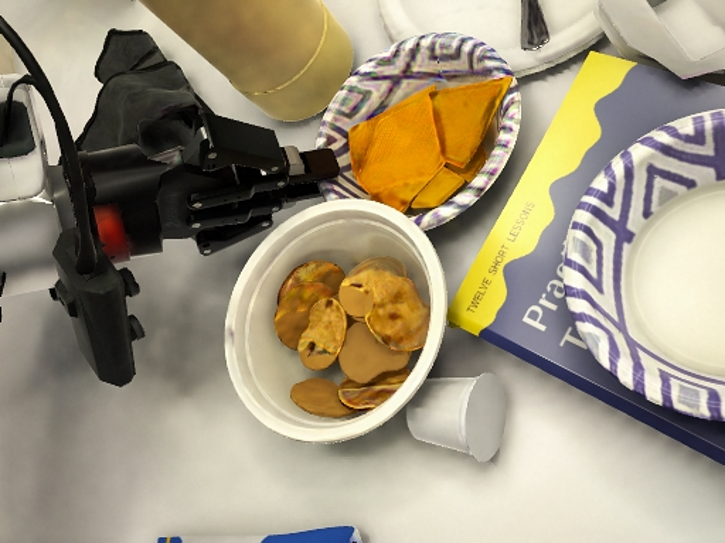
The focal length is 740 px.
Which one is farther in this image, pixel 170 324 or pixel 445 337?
pixel 170 324

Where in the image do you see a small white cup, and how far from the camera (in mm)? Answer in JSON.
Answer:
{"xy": [451, 413], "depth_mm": 413}

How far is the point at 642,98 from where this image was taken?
16.53 inches

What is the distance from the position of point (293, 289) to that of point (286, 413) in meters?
0.088

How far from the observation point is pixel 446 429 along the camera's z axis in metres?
0.415

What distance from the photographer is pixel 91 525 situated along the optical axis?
0.565 metres

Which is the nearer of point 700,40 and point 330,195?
point 700,40

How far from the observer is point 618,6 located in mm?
435

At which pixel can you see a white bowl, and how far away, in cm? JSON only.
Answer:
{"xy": [349, 246], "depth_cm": 50.5}

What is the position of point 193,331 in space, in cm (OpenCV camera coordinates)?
(-13.3, 4.7, 57.9)

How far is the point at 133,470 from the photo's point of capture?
1.847ft

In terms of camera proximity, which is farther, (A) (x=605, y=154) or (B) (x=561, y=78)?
(B) (x=561, y=78)

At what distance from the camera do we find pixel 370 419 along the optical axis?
41.7cm

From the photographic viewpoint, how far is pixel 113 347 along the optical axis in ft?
1.391

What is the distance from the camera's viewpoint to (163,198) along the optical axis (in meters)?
0.466

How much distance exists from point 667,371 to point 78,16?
71.2 centimetres

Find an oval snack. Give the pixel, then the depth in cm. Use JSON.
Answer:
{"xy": [327, 334], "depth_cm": 49.2}

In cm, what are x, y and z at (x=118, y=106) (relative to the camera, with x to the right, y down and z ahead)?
(-20.8, -14.0, 62.6)

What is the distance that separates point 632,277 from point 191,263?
0.354m

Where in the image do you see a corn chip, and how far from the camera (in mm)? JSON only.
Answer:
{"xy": [438, 193], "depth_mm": 492}

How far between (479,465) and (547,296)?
113 mm
